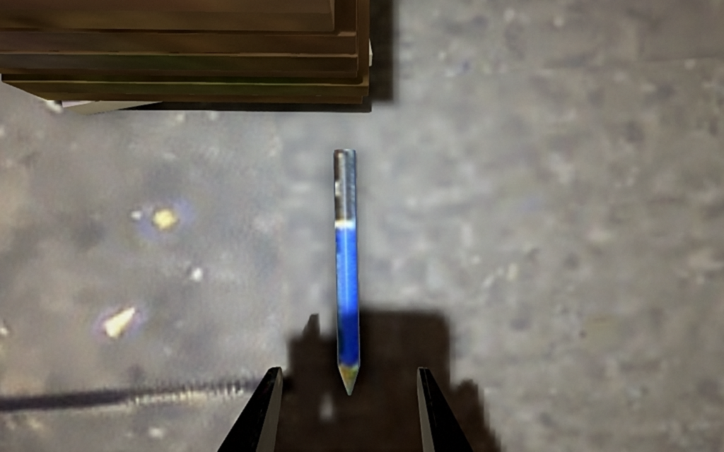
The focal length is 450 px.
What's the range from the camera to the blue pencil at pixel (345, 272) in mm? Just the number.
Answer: 164
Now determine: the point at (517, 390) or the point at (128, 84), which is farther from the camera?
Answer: point at (517, 390)
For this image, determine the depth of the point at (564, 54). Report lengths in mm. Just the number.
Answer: 173
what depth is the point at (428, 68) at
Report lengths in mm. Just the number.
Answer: 172
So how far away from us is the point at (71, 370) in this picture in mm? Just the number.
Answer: 172
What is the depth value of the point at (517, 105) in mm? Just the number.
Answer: 173
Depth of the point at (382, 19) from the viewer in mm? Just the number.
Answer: 172
